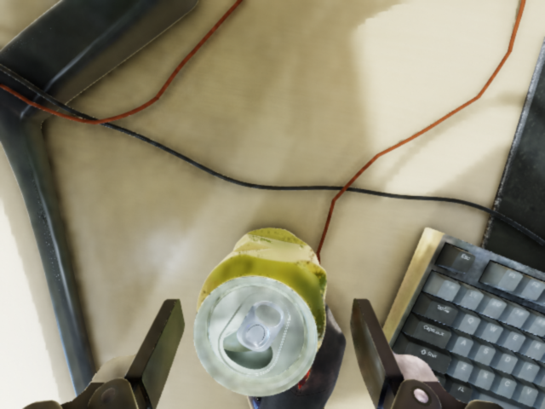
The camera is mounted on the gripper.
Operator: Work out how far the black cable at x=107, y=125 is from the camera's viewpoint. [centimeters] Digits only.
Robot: 19.5
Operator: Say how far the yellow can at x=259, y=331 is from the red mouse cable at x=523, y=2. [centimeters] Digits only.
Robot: 31.5
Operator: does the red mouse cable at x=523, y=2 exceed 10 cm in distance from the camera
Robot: yes
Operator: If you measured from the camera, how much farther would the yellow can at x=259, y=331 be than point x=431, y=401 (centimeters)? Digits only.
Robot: 3.0
